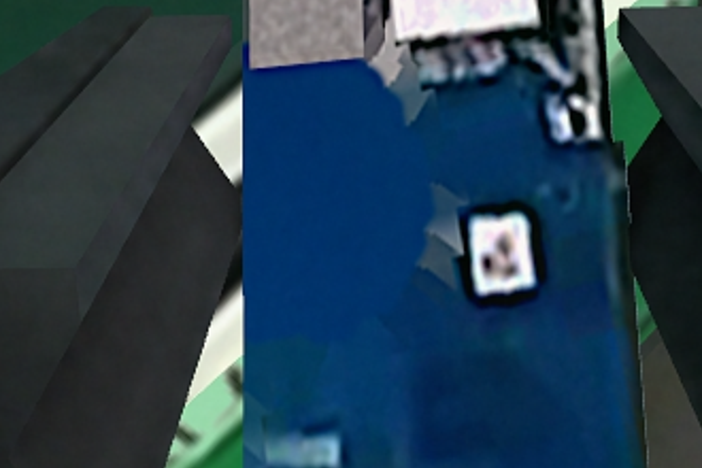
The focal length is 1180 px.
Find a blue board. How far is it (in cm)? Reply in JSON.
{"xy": [475, 413], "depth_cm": 10.5}
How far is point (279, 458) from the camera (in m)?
0.109
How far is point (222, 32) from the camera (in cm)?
10.4
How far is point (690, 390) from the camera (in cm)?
8.3
